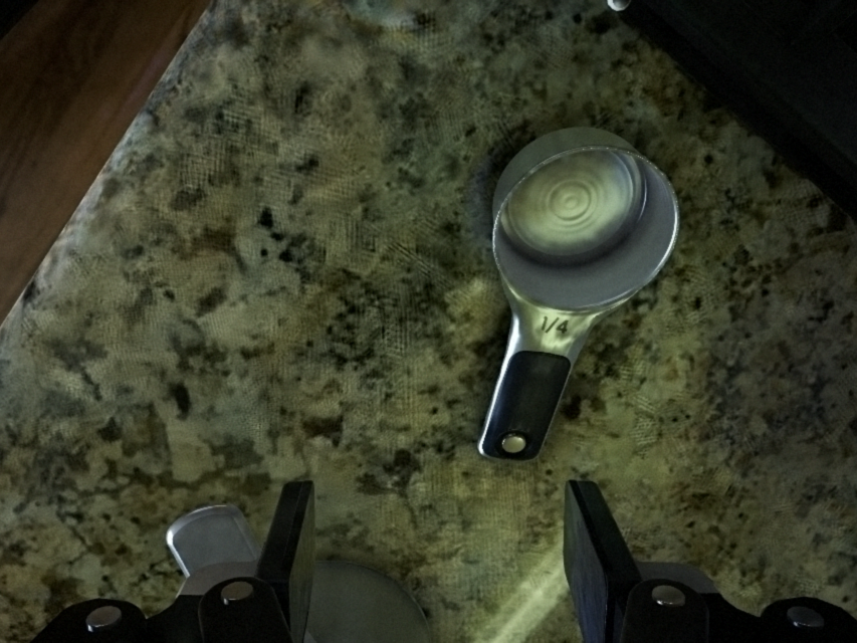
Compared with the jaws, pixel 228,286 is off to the left.
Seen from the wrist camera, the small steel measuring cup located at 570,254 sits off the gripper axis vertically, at four centimetres up.
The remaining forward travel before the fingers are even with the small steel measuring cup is twelve centimetres.
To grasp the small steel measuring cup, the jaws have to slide right.
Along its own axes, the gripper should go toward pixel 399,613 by one centimetre left and ten centimetres down.
